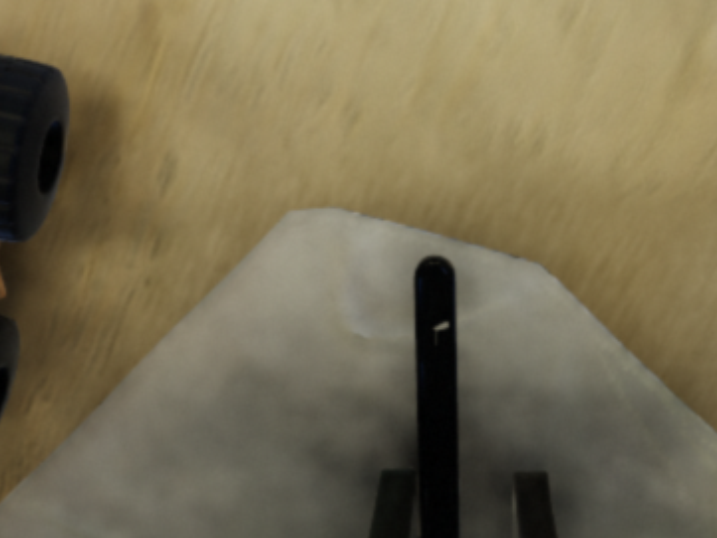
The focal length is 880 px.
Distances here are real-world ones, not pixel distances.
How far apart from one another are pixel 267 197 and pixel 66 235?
40 millimetres

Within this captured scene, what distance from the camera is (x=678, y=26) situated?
151 millimetres

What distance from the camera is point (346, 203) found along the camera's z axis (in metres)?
0.17

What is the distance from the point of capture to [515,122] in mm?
160

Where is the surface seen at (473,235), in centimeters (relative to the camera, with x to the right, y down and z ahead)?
(2.2, -0.6, 16.8)

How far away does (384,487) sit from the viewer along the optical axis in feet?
0.55

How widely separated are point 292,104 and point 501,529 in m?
0.10

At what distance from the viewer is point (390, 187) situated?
0.17 m

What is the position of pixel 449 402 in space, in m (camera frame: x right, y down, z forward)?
(0.018, 0.027, 0.176)

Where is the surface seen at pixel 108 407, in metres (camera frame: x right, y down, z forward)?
(-0.051, 0.028, 0.189)

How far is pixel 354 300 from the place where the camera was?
173 millimetres

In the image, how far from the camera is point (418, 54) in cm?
15.8

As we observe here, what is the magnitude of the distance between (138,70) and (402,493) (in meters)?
0.09

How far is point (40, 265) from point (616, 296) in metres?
0.11

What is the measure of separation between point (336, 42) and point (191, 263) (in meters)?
0.05

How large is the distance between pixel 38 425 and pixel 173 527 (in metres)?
0.04

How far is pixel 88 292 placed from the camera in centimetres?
18.2

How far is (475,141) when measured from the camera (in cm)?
16.2
